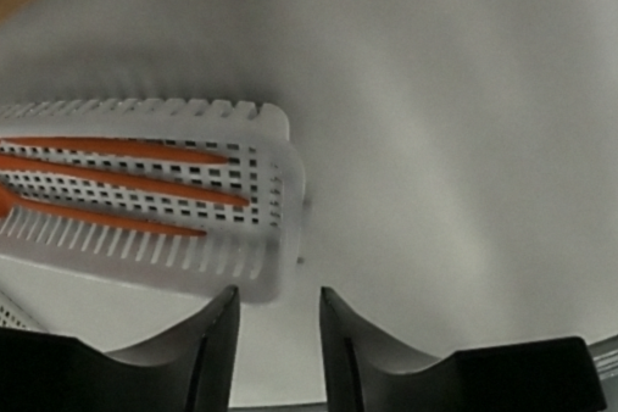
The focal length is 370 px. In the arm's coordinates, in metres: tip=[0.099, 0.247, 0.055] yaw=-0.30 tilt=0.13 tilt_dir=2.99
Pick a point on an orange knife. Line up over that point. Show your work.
Orange knife: at (171, 188)
Going straight down, the gripper lands at: (282, 261)
Gap right in the image ~ -0.059 m
Gap up in the image ~ 0.006 m
Image right, in the arm's axes = (cos(yaw), sin(yaw)) = (cos(-0.30), sin(-0.30)) = (0.955, -0.296)
Image up, in the arm's axes = (-sin(yaw), cos(yaw)) = (0.296, 0.955)
Move = gap right * image right + gap up * image up = -0.059 * (0.955, -0.296) + 0.006 * (0.296, 0.955) = (-0.055, 0.023) m
New position = tip + move = (0.099, 0.247) + (-0.055, 0.023) = (0.044, 0.270) m
Distance to move = sqrt((-0.055)**2 + 0.023**2) = 0.060 m
Lined up already (within 0.02 m)? 0.060 >= 0.02, so no
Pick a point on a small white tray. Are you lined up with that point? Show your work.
Small white tray: at (161, 121)
Going straight down, the gripper lands at: (282, 261)
Gap right in the image ~ -0.038 m
Gap up in the image ~ 0.063 m
Image right, in the arm's axes = (cos(yaw), sin(yaw)) = (cos(-0.30), sin(-0.30)) = (0.955, -0.296)
Image up, in the arm's axes = (-sin(yaw), cos(yaw)) = (0.296, 0.955)
Move = gap right * image right + gap up * image up = -0.038 * (0.955, -0.296) + 0.063 * (0.296, 0.955) = (-0.018, 0.071) m
New position = tip + move = (0.099, 0.247) + (-0.018, 0.071) = (0.081, 0.318) m
Distance to move = sqrt((-0.018)**2 + 0.071**2) = 0.073 m
Lined up (within 0.02 m)? 0.073 >= 0.02, so no
